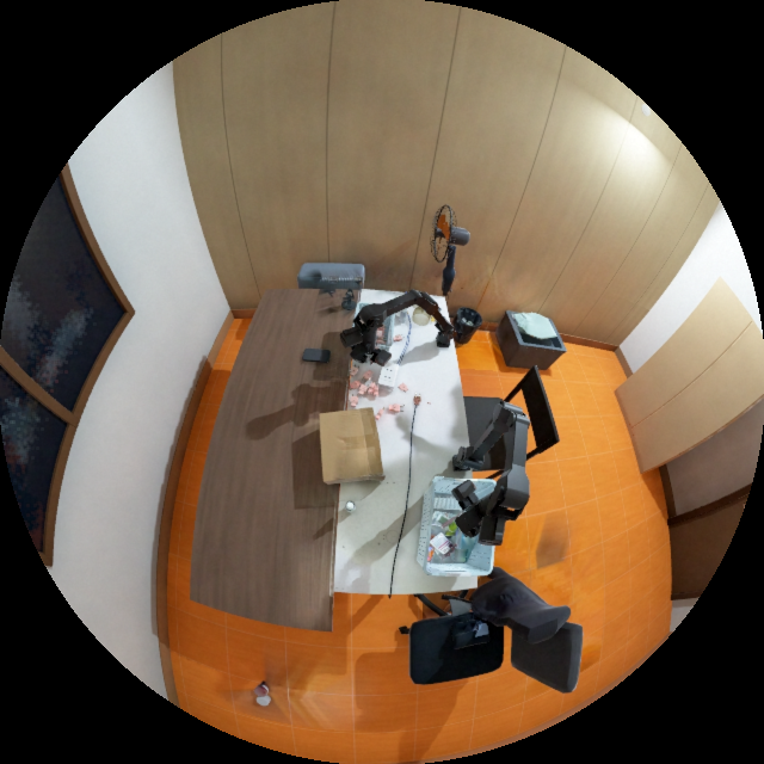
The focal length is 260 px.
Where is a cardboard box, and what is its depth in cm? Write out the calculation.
Location: (338, 439)
Edges: (321, 448), (379, 443)
Apparent size = √((379 - 321)² + (448 - 443)²) = 58 px
Real size ≈ 20.1 cm
Distance from the camera = focal length · real size / apparent size = 260 · 20.1 / 58 = 90.1 cm
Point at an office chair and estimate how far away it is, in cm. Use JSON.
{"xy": [533, 621], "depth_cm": 53.4}
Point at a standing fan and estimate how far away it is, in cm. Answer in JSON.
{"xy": [448, 276], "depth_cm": 162.0}
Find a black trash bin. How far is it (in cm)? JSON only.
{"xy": [464, 334], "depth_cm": 215.9}
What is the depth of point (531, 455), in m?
1.139
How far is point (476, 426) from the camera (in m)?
1.364
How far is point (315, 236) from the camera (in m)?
1.646
